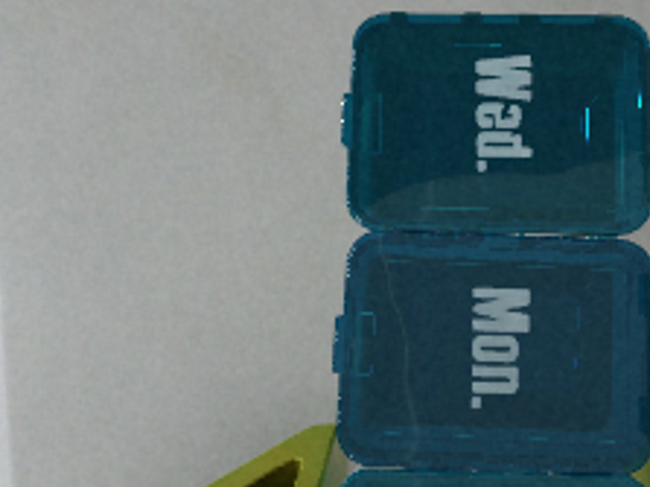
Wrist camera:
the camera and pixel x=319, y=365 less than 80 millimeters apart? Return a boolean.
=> false
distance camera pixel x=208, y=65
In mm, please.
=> 166 millimeters
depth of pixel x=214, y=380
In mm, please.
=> 160 millimeters
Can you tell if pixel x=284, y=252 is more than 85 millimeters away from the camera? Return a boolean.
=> true
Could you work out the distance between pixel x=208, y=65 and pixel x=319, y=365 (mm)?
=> 63 millimeters
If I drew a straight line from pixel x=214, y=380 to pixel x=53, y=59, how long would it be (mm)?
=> 70 millimeters
